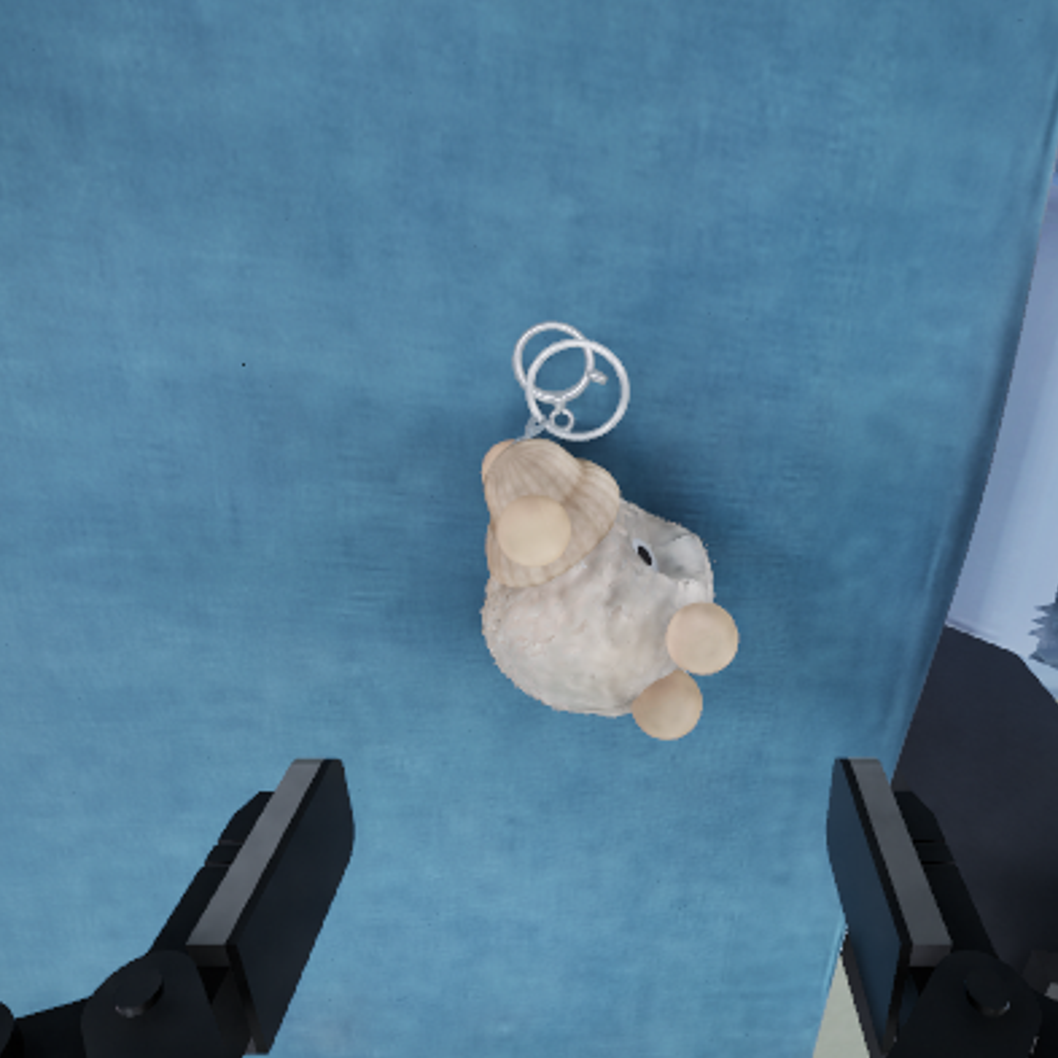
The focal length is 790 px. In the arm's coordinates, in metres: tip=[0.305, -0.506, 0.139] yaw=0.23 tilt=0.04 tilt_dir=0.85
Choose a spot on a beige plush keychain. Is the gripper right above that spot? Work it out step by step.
Beige plush keychain: at (569, 577)
Where the gripper would land: (597, 648)
Error right in the picture ~ -0.006 m
Error up in the picture ~ 0.013 m
Picture right, in the arm's axes = (cos(yaw), sin(yaw)) = (cos(0.23), sin(0.23)) = (0.974, 0.228)
Picture up, in the arm's axes = (-sin(yaw), cos(yaw)) = (-0.228, 0.974)
Move = error right * picture right + error up * picture up = -0.006 * (0.974, 0.228) + 0.013 * (-0.228, 0.974) = (-0.009, 0.011) m
Target = tip + move = (0.305, -0.506) + (-0.009, 0.011) = (0.296, -0.495) m
Distance to move = sqrt((-0.009)**2 + 0.011**2) = 0.014 m
Lined up (within 0.02 m)? 0.014 < 0.02, so yes
